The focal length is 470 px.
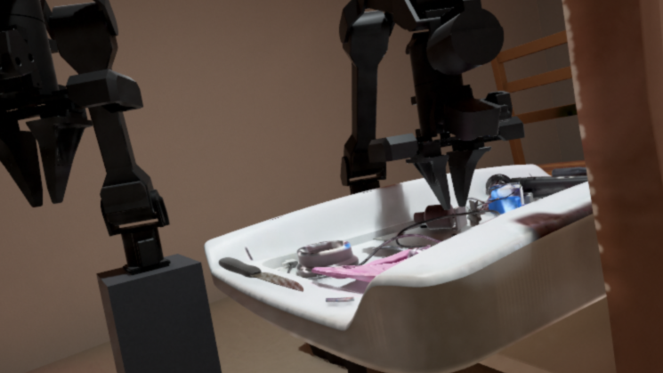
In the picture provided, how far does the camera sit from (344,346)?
329mm

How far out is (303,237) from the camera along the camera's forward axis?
0.646 m

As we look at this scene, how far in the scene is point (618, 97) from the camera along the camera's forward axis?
30.0 centimetres

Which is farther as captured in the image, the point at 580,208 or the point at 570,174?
the point at 570,174

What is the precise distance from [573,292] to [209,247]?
1.330 feet

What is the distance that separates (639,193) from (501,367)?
20.5 cm

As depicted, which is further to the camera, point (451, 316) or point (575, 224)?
point (575, 224)

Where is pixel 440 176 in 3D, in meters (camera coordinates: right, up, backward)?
(0.130, 0.011, -0.579)

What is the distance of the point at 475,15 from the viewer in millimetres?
489

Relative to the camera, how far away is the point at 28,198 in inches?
15.57

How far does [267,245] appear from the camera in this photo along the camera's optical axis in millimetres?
618

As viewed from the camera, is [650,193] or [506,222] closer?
[650,193]

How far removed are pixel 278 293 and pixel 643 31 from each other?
0.324 meters

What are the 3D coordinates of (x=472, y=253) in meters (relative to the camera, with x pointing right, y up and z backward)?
(0.090, -0.043, -0.305)

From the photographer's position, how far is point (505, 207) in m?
0.721

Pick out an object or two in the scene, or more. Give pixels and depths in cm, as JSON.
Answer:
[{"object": "gray handled knife", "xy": [246, 272], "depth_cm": 48.4}, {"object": "wooden chair", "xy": [502, 55], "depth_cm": 182.6}]

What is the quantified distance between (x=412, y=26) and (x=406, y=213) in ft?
0.988

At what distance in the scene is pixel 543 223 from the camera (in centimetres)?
33.8
